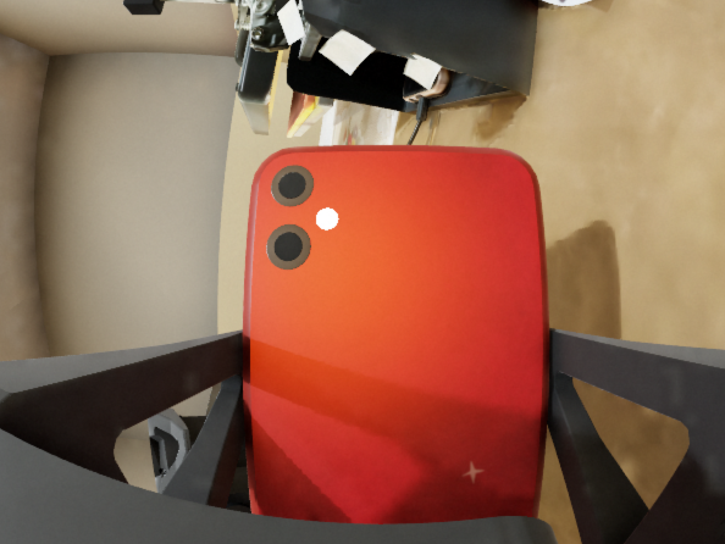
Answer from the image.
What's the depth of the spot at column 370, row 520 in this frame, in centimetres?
8.1
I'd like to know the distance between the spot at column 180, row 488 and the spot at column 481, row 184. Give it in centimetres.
10.3
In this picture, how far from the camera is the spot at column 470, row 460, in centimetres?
8.2
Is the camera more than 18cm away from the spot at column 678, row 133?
No.
